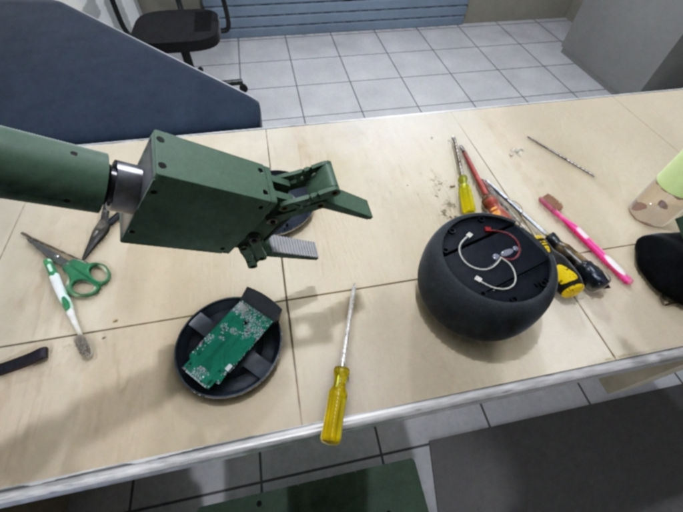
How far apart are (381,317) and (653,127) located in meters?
0.771

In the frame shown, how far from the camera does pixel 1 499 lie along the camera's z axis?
1.137 ft

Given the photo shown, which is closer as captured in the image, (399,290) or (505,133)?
(399,290)

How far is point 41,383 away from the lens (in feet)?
1.348

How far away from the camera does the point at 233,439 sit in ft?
1.248

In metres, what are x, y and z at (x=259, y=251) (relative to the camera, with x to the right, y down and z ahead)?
(-0.086, -0.005, 0.362)

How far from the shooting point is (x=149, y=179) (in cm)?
23.3

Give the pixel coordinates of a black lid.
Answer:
(221, 338)

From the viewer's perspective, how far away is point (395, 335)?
0.456m

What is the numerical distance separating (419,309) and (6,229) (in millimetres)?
651

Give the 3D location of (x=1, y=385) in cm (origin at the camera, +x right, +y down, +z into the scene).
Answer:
(-40.2, 15.3, 40.9)

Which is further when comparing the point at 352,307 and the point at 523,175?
the point at 523,175

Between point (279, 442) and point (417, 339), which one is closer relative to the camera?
point (279, 442)

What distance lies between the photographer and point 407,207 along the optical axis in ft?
1.944

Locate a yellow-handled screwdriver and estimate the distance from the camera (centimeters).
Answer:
[469, 198], 57.8 centimeters

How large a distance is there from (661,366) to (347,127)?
4.051 ft

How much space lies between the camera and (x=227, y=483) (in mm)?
1122

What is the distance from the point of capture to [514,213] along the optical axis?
1.935 ft

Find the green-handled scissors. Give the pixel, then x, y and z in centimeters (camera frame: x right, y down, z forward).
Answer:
(82, 269), at (-37.0, 2.0, 49.4)

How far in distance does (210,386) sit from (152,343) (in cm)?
11.0
